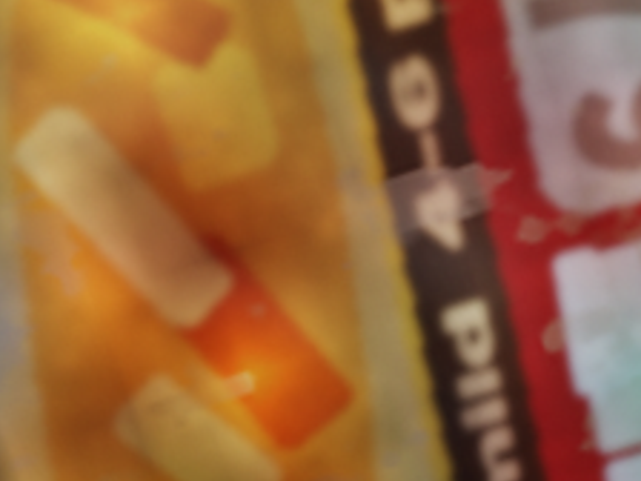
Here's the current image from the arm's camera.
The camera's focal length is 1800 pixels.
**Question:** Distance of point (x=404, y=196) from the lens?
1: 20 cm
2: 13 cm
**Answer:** 2

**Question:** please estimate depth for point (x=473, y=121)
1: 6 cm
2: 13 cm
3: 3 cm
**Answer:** 2

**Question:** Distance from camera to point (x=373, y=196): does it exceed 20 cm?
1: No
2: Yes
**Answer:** 1

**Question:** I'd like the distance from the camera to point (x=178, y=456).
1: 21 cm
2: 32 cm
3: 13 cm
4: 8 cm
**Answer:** 3

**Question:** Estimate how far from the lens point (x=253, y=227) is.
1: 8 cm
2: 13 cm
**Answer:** 2

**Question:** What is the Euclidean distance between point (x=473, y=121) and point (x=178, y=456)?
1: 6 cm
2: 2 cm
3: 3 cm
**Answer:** 3

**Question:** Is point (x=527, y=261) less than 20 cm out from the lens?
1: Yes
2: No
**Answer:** 1

